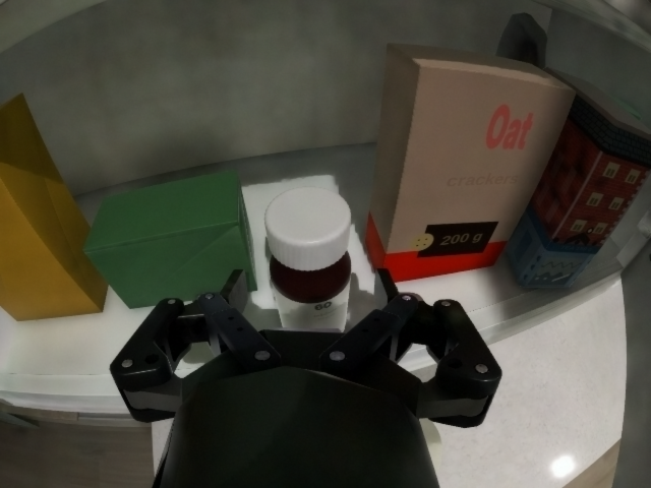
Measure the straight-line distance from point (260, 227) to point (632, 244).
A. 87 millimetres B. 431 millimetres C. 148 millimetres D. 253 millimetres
B
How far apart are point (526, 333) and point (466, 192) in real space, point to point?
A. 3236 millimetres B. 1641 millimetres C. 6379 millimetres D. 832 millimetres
D
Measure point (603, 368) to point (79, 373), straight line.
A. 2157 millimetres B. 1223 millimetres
B
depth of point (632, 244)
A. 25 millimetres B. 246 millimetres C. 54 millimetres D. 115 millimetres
B
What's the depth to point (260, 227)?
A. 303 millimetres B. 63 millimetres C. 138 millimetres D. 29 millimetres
A
